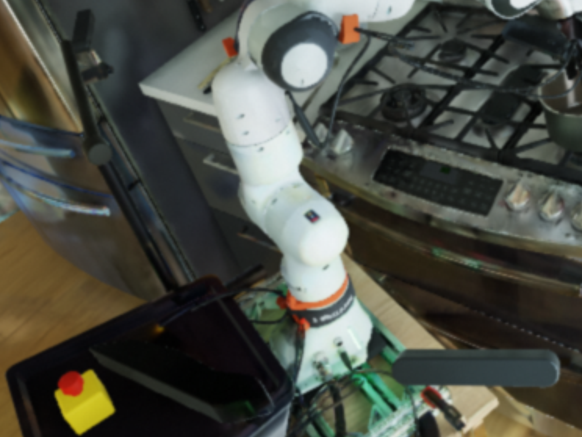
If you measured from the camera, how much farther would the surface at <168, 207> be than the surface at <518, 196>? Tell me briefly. The surface at <168, 207> is farther by 3.5 ft.
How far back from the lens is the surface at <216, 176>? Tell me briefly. 7.9 ft, roughly.
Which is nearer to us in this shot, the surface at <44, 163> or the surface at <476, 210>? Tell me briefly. Pretty sure it's the surface at <476, 210>.
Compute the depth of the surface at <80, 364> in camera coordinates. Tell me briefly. Roughly 5.0 ft from the viewpoint.
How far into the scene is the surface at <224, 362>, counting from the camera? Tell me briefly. About 4.7 ft from the camera.
